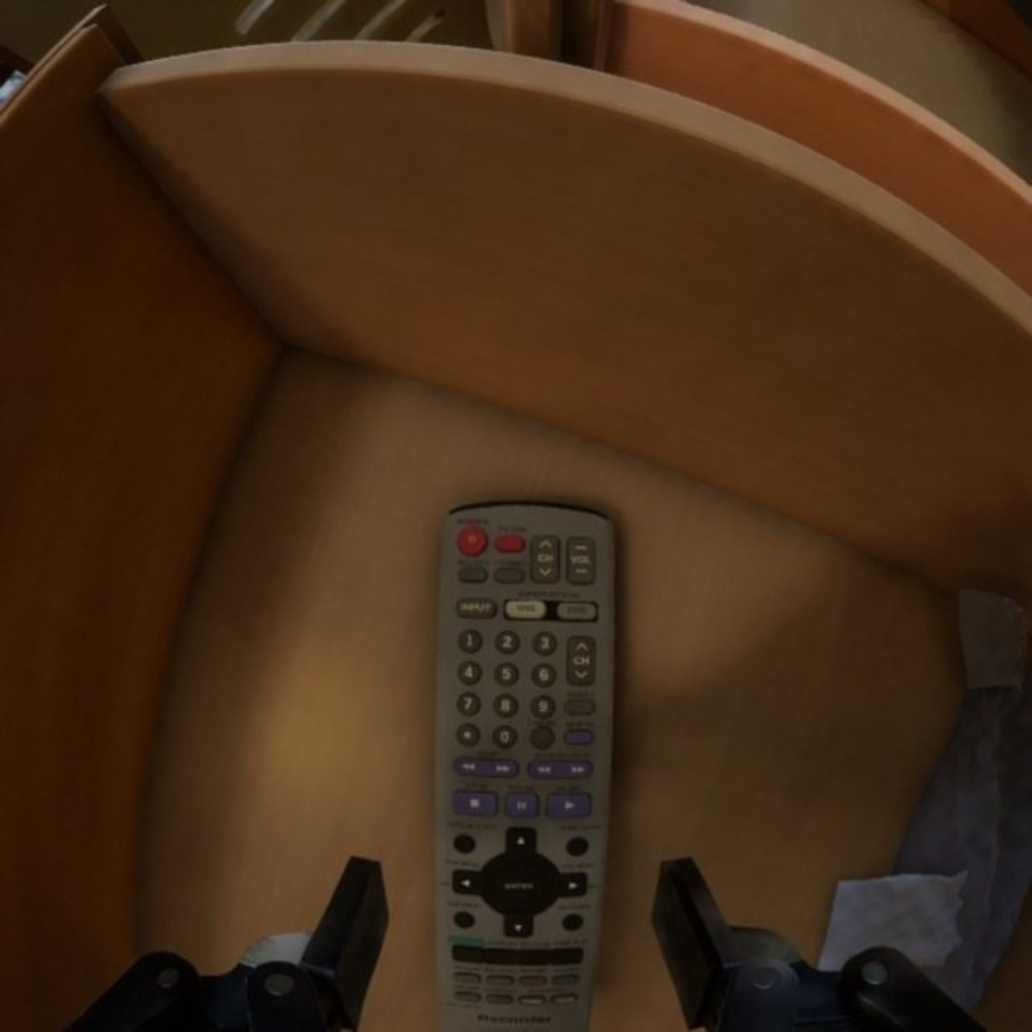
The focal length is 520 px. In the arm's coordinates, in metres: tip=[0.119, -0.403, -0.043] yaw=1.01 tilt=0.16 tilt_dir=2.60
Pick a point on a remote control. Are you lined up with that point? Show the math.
Remote control: at (499, 603)
Spot straight below the gripper: (520, 833)
Error right in the picture: about -0.006 m
Error up in the picture: about 0.067 m
Picture right, in the arm's axes = (cos(yaw), sin(yaw)) = (cos(1.01), sin(1.01)) = (0.532, 0.847)
Picture up, in the arm's axes = (-sin(yaw), cos(yaw)) = (-0.847, 0.532)
Move = error right * picture right + error up * picture up = -0.006 * (0.532, 0.847) + 0.067 * (-0.847, 0.532) = (-0.060, 0.031) m
Goal = tip + move = (0.119, -0.403) + (-0.060, 0.031) = (0.059, -0.372) m
Distance to move = sqrt((-0.060)^2 + 0.031^2) = 0.068 m
Lined up (within 0.02 m)? 0.068 >= 0.02, so no
